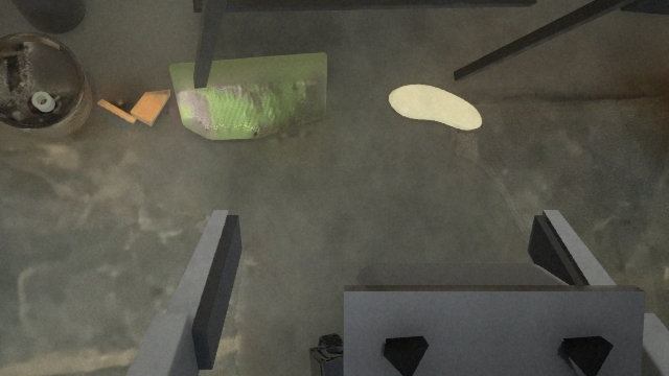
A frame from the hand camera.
dist the point at (x=203, y=236) to the dark round pot at pixel (x=47, y=87)?
=> approx. 1.26 m
If I'm looking through this camera, how far away is the point at (x=192, y=349)?
=> approx. 0.11 m
Tell me the distance between the camera and the dark round pot at pixel (x=47, y=87).
=> approx. 1.22 m
